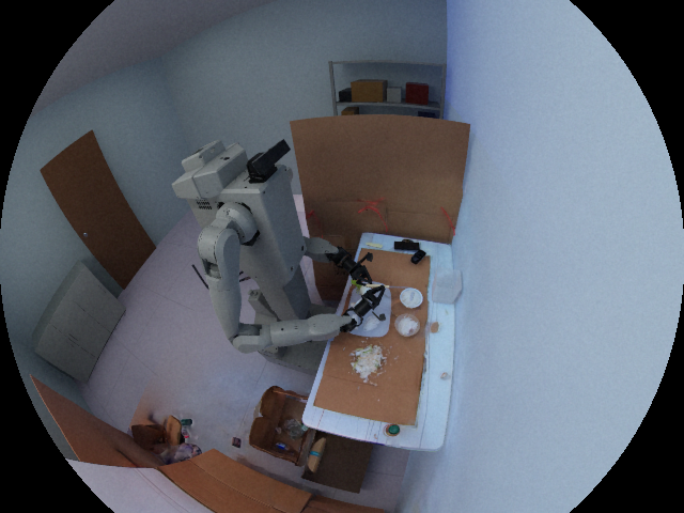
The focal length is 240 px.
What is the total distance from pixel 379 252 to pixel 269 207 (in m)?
0.844

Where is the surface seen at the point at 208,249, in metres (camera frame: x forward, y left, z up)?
(0.623, 0.394, 0.021)

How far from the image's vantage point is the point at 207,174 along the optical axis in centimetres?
63.1

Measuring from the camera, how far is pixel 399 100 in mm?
1823

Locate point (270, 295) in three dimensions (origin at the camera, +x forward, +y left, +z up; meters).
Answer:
(1.110, 0.348, -0.191)

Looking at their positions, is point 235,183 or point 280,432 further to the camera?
point 280,432

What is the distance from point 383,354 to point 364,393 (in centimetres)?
20.0

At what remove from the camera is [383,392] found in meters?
0.866

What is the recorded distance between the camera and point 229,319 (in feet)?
2.477

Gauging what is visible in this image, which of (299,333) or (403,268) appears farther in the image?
(403,268)

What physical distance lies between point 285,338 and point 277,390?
2.026 feet

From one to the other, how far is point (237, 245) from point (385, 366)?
77.4 cm

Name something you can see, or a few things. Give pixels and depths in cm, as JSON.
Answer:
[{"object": "clear plastic bin", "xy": [448, 293], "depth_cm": 106.8}, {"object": "open brown trash box", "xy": [275, 414], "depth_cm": 128.8}]

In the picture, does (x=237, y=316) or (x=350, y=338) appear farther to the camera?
(x=350, y=338)

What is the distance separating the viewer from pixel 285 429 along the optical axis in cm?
128.5

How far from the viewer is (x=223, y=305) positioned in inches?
28.39

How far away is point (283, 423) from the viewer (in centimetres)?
134.3

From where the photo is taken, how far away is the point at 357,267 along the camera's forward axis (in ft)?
3.388
